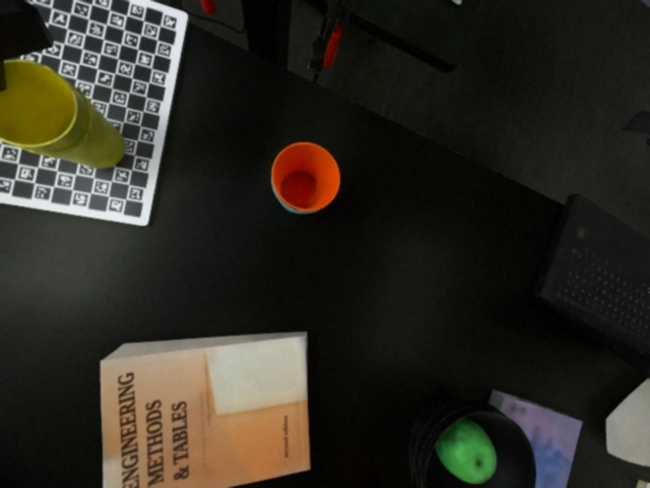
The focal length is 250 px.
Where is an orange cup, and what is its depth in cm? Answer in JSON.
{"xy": [294, 179], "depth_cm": 35.5}
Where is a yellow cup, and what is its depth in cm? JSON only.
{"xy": [106, 150], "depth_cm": 28.7}
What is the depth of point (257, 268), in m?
0.365
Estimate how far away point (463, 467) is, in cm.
33.0
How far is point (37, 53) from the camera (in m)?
0.305
